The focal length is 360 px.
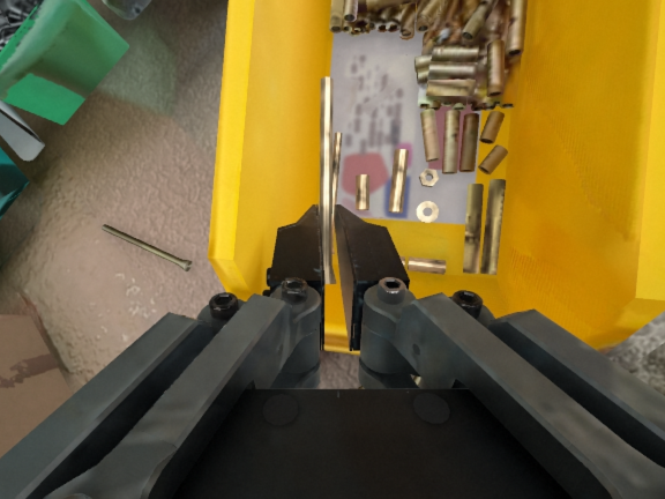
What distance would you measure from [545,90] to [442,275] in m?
0.105

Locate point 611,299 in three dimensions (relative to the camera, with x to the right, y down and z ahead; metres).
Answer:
(0.086, 0.016, 0.118)

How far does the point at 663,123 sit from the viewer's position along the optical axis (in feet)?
0.355

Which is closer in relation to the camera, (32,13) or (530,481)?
(530,481)

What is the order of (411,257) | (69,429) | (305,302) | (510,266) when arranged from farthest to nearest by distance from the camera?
(411,257), (510,266), (305,302), (69,429)

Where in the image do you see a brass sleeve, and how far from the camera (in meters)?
(515, 8), 0.198 meters

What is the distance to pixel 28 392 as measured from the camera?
231 mm

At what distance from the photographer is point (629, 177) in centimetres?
11.5

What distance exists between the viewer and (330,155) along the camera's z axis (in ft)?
0.434

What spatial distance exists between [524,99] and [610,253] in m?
0.112

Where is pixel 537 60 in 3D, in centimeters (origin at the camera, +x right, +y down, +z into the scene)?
(10.1, -9.4, 18.7)

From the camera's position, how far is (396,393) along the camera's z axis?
0.164 feet

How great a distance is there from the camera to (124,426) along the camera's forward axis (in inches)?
1.62

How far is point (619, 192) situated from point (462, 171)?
10.4 centimetres

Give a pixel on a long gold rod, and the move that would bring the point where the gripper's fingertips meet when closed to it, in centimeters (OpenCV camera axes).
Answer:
(327, 181), offset (0.1, -1.0, -0.4)

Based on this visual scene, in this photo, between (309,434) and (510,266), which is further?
(510,266)

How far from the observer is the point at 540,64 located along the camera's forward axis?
0.182m

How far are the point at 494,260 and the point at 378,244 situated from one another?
14.2 centimetres

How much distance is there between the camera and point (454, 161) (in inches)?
8.37
